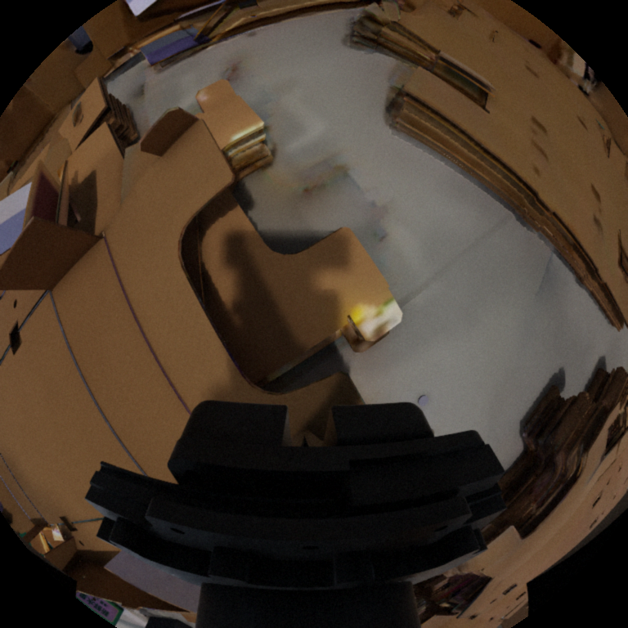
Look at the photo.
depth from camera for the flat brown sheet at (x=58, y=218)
13cm
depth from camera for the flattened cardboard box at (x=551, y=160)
21cm
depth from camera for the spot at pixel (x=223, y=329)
19cm
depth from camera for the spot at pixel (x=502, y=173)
22cm
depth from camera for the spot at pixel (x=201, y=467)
3cm
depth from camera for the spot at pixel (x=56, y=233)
11cm
